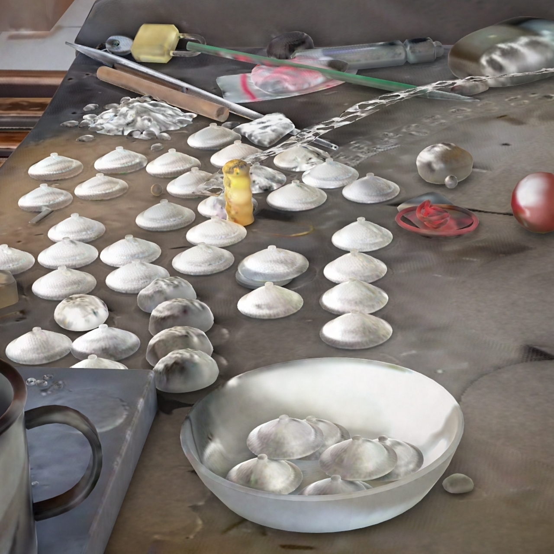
which of the yellow cylinder at column 237, row 191 and point column 56, row 378 does the camera see from farther away
Answer:
The yellow cylinder at column 237, row 191.
i need the depth for the white lid at column 163, row 219
Answer:
99.9 cm.
Find the distance between the green rod at column 258, row 58 and the camera.
Answer:
116.9 cm.
Is the pale yellow padlock at column 150, row 45 in front of point column 259, row 170, as seen from the camera? (yes/no)
Answer:
No.
Tell me the distance between the white lid at column 163, row 219 and the pale yellow padlock at column 150, row 45.
Answer:
23.0 cm.
Check if the pearly white dome at column 73, row 310 is closer to camera than point column 374, row 455. (yes/no)
Answer:
No.
Taking 74 cm as the threshold, is point column 397, row 93 beyond it from the camera? (yes/no)
Answer:
Yes.
